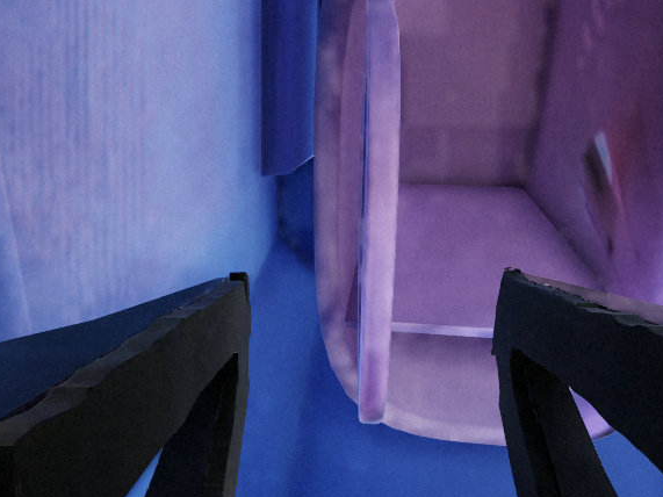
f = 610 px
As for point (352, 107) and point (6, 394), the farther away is point (352, 107).
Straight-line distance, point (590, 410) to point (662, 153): 4.1 inches.
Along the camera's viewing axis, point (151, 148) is 6.9 inches out.
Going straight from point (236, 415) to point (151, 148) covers 4.3 inches.
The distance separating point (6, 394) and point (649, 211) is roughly 9.1 inches.
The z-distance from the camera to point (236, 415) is 3.4 inches.
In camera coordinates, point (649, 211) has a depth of 8.8 inches.
